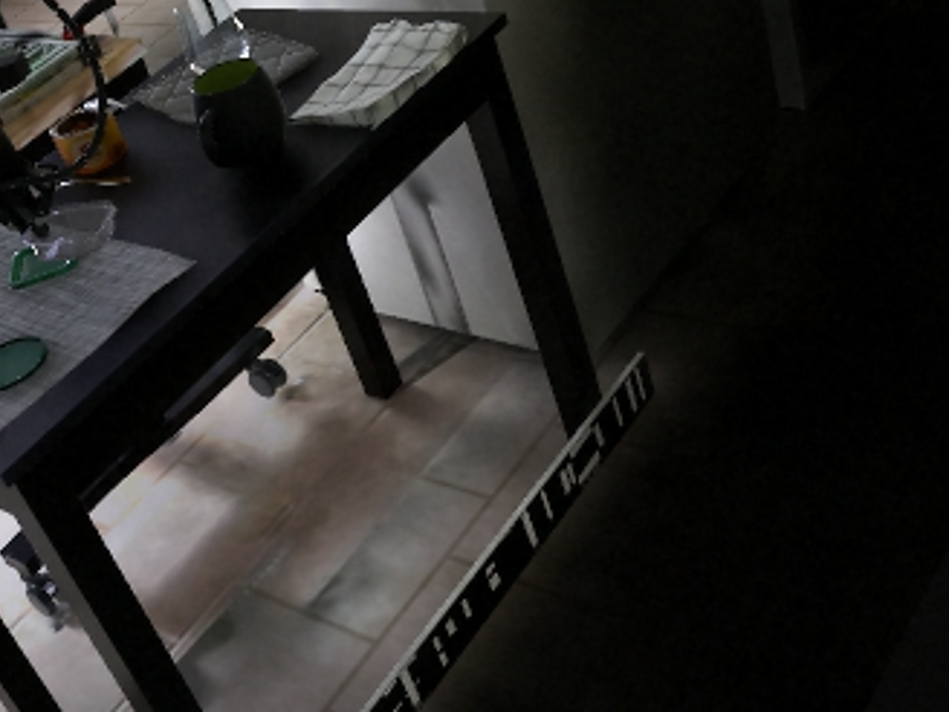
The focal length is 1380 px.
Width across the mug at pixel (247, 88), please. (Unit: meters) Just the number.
0.11
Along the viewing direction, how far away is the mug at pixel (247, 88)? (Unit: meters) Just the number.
1.61
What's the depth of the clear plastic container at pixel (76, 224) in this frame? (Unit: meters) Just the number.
1.56
